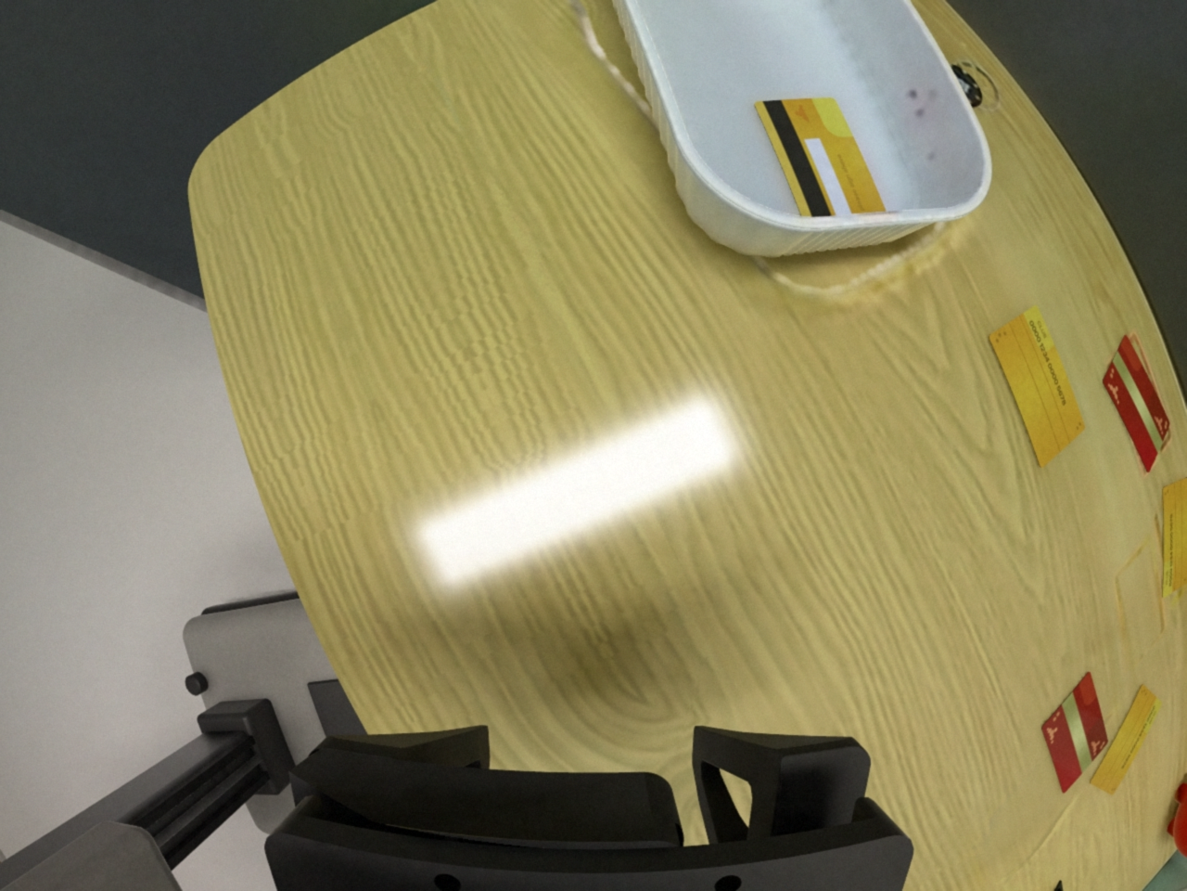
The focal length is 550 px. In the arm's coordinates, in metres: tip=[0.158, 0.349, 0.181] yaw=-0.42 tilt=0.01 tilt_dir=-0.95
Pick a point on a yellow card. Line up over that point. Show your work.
Yellow card: at (829, 152)
Spot straight below the gripper: (590, 658)
Gap right in the picture ~ 0.134 m
Gap up in the picture ~ 0.265 m
Picture right, in the arm's axes = (cos(yaw), sin(yaw)) = (cos(-0.42), sin(-0.42)) = (0.913, -0.408)
Picture up, in the arm's axes = (-sin(yaw), cos(yaw)) = (0.408, 0.913)
Move = gap right * picture right + gap up * picture up = 0.134 * (0.913, -0.408) + 0.265 * (0.408, 0.913) = (0.230, 0.187) m
Goal = tip + move = (0.158, 0.349) + (0.230, 0.187) = (0.388, 0.536) m
Distance to move = sqrt(0.230**2 + 0.187**2) = 0.296 m
Lined up before moving (within 0.02 m)? 0.296 >= 0.02, so no
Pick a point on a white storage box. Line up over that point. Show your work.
White storage box: at (773, 41)
Spot straight below the gripper: (590, 658)
Gap right in the picture ~ 0.114 m
Gap up in the picture ~ 0.351 m
Picture right, in the arm's axes = (cos(yaw), sin(yaw)) = (cos(-0.42), sin(-0.42)) = (0.913, -0.408)
Picture up, in the arm's axes = (-sin(yaw), cos(yaw)) = (0.408, 0.913)
Move = gap right * picture right + gap up * picture up = 0.114 * (0.913, -0.408) + 0.351 * (0.408, 0.913) = (0.247, 0.274) m
Goal = tip + move = (0.158, 0.349) + (0.247, 0.274) = (0.405, 0.623) m
Distance to move = sqrt(0.247**2 + 0.274**2) = 0.369 m
Lined up before moving (within 0.02 m)? 0.369 >= 0.02, so no
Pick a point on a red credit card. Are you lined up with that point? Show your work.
Red credit card: at (1067, 736)
Spot straight below the gripper: (590, 658)
Gap right in the picture ~ 0.329 m
Gap up in the picture ~ -0.101 m
Picture right, in the arm's axes = (cos(yaw), sin(yaw)) = (cos(-0.42), sin(-0.42)) = (0.913, -0.408)
Picture up, in the arm's axes = (-sin(yaw), cos(yaw)) = (0.408, 0.913)
Move = gap right * picture right + gap up * picture up = 0.329 * (0.913, -0.408) + (-0.101) * (0.408, 0.913) = (0.259, -0.226) m
Goal = tip + move = (0.158, 0.349) + (0.259, -0.226) = (0.417, 0.123) m
Distance to move = sqrt(0.259**2 + (-0.226)**2) = 0.344 m
Lined up (within 0.02 m)? 0.344 >= 0.02, so no
